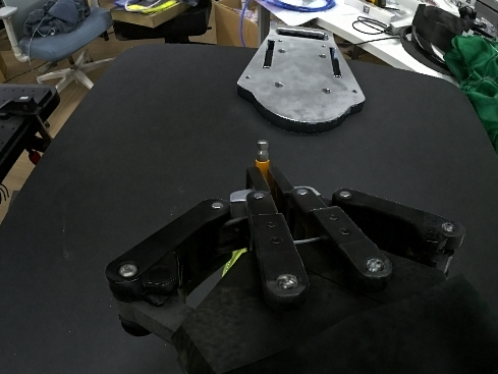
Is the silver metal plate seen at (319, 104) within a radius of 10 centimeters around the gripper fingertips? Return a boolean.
false
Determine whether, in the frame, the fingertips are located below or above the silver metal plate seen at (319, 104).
below
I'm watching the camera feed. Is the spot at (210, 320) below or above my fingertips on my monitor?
below
